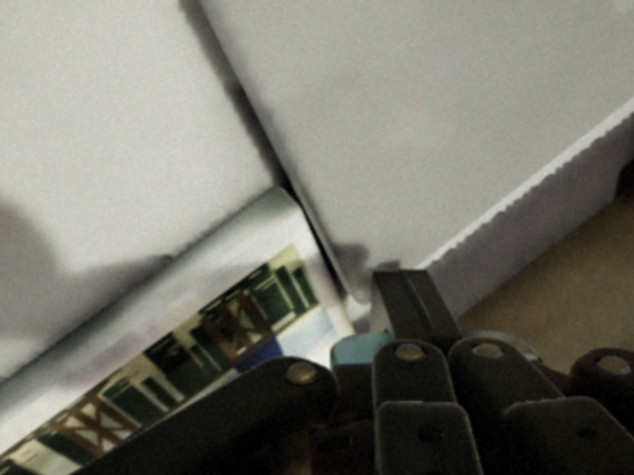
**Question:** From fingertips to point (551, 222), what's the distance?
A. 0.169 metres
B. 0.359 metres
C. 0.080 metres
**Answer:** C

**Question:** What does the arm have to do, in the gripper's frame, to bring its fingertips to point (540, 347)?
A. right 0.050 metres, up 0.033 metres, forward 0.045 metres
B. left 0.050 metres, up 0.033 metres, forward 0.045 metres
C. right 0.050 metres, down 0.033 metres, forward 0.045 metres
D. left 0.050 metres, down 0.033 metres, forward 0.045 metres
**Answer:** C

**Question:** Is point (548, 299) located at the right of the gripper, in this picture?
A. No
B. Yes
**Answer:** B

**Question:** Along the approach direction, how far must the gripper still advance to reach point (548, 299)?
A. 0.031 metres
B. 0.056 metres
**Answer:** B

